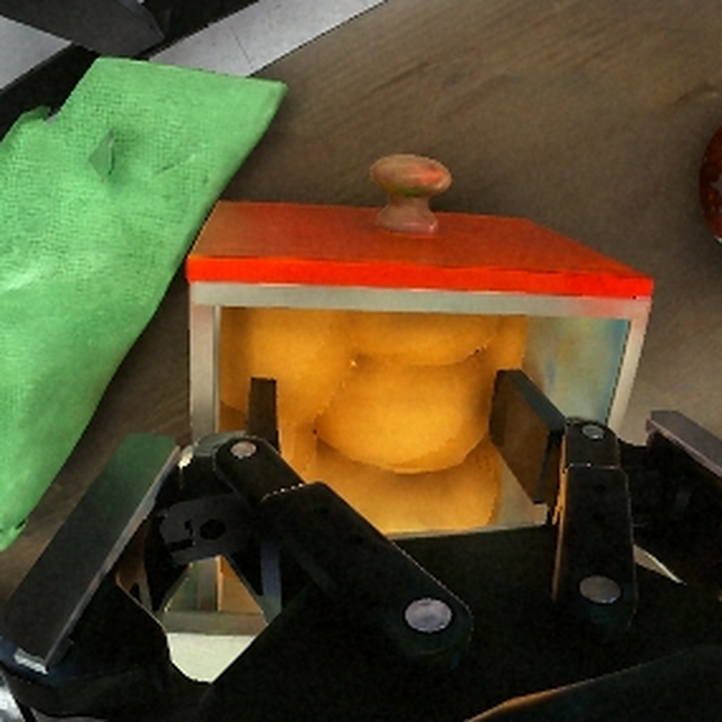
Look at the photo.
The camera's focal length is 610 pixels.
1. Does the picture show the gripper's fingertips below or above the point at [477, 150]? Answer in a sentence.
The gripper's fingertips appear below the point at [477, 150] in the picture.
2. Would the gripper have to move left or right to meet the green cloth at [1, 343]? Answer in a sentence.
The lateral correction needed for the green cloth is to the left.
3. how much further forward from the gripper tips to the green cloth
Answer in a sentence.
To be level with the green cloth, the gripper must still advance 4.1cm.
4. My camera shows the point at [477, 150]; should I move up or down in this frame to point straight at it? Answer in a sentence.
For pointing at the point at [477, 150], the required shift in the wrist image is up.
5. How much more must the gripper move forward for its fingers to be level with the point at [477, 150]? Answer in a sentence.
Projected onto the approach axis, the distance from the fingertips to the point at [477, 150] comes to 6.8cm.
